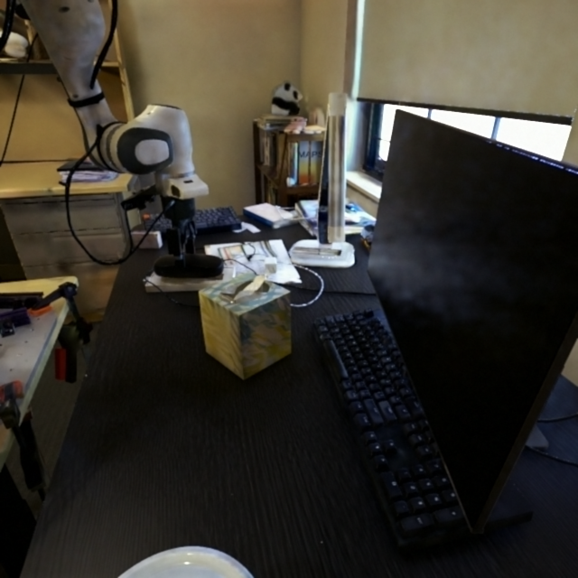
Find the depth of the black monitor seen at column 500, row 292.
(1) 15 cm (2) 72 cm (3) 156 cm (4) 33 cm
Answer: (4) 33 cm
Say whether the blue grey keyboard seen at column 209, row 220 sits closer to the lens than the tissue box seen at column 239, row 308 does.
(1) No (2) Yes
Answer: (1) No
depth from camera for the spot at pixel column 540, row 377
(1) 28 cm (2) 39 cm
Answer: (1) 28 cm
Straight-line distance, the toy panda seen at column 283, row 101 to the desk lamp seen at column 330, row 193?
(1) 137 cm (2) 220 cm
Answer: (1) 137 cm
